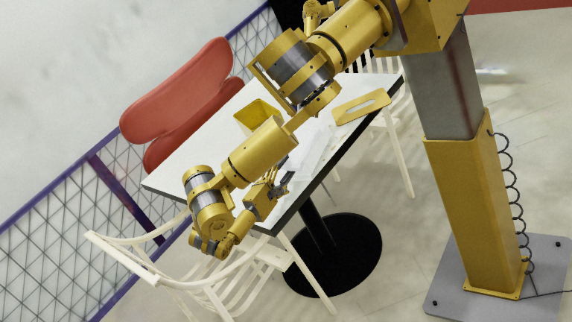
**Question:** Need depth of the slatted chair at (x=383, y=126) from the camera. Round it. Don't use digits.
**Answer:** Two hundred twenty centimetres

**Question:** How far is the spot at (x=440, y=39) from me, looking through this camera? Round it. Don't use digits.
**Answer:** One hundred twelve centimetres

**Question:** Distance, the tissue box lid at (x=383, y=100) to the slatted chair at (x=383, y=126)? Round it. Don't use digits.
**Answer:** Forty-nine centimetres

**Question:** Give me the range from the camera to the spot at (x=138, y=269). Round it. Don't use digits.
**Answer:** One hundred forty-nine centimetres

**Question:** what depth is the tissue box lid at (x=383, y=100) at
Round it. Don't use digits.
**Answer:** One hundred seventy-two centimetres

